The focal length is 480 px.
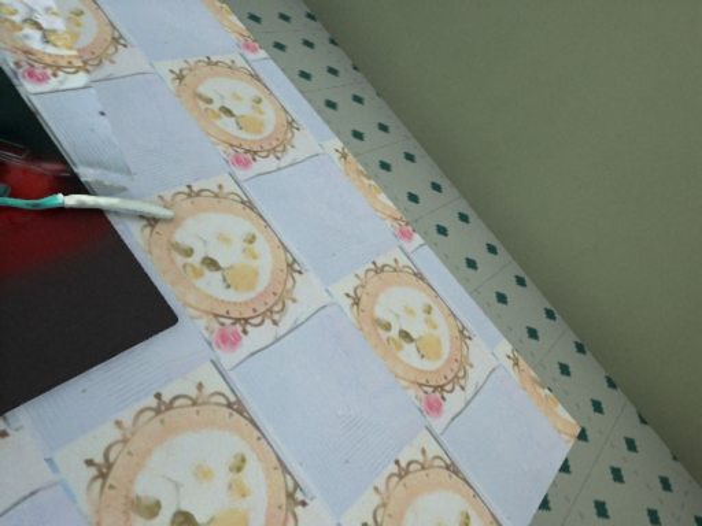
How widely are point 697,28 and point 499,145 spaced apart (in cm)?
61.9

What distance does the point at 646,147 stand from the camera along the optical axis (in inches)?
55.01

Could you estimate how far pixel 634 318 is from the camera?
1585 mm

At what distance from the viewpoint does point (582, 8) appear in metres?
1.390

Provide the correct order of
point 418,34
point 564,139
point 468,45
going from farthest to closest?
point 418,34 > point 468,45 > point 564,139

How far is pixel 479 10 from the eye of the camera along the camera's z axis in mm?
1590

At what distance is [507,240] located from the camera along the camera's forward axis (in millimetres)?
1803

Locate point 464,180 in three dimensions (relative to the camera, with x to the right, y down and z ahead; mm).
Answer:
(431, -316, 1844)

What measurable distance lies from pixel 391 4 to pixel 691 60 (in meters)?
1.014

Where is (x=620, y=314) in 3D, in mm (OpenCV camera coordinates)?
(897, 171, 1611)

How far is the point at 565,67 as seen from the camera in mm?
1472

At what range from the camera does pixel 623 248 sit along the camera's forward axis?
1.535 meters

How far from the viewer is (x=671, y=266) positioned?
1458mm

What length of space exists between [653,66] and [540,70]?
31.2cm

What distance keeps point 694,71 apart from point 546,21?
0.433 m

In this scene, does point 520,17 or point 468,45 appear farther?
point 468,45

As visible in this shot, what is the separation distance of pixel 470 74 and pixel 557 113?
33.4 centimetres

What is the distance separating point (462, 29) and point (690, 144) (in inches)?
31.23

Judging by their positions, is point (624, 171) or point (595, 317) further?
point (595, 317)

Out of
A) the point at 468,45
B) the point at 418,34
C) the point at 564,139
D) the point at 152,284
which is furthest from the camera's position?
the point at 418,34

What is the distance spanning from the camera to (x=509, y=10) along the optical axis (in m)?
1.526

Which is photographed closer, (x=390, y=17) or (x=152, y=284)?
(x=152, y=284)

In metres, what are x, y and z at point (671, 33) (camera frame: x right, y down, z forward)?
(0.842, -0.604, 1.272)
